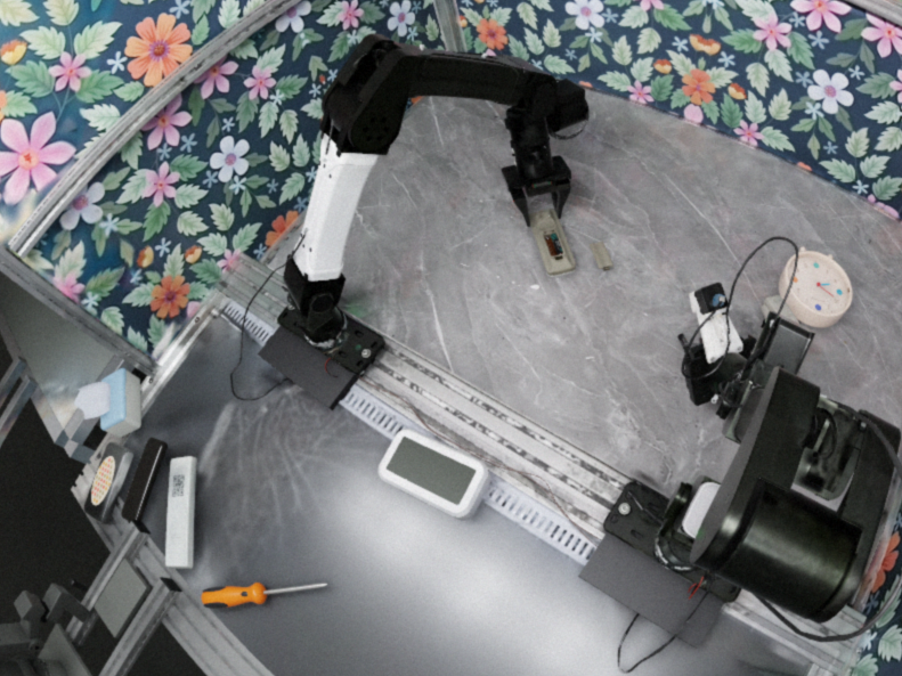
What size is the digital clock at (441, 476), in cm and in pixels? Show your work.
Real size ≈ 14.0 cm
Opposite edges: (387, 449), (483, 497)
Size in the image = √((483 − 387)² + (497 − 449)²) = 107 px
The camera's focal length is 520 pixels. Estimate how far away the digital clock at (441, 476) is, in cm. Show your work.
Distance from the camera = focal length × real size / size in the image = 520 × 14.0 / 107 = 68.0 cm
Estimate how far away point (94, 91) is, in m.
0.561
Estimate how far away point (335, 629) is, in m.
0.631
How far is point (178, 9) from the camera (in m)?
0.593
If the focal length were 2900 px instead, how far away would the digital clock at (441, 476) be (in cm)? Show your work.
Distance from the camera = focal length × real size / size in the image = 2900 × 14.0 / 107 = 379.4 cm
